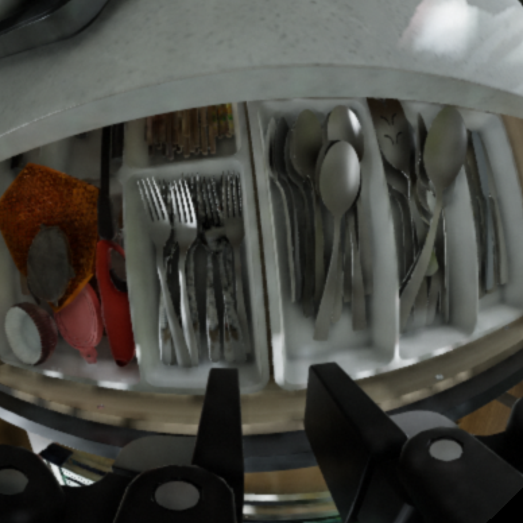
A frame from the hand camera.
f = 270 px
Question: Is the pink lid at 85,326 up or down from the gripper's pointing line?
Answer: down

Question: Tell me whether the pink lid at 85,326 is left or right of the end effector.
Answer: left

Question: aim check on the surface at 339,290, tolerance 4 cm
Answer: no

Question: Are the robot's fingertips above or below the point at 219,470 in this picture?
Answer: above

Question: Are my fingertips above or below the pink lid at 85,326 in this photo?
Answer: below

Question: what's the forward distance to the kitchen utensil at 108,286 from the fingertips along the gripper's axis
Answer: approximately 18.4 cm

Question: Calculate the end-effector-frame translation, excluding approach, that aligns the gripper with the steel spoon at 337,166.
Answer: 8.7 cm right, then 12.1 cm up

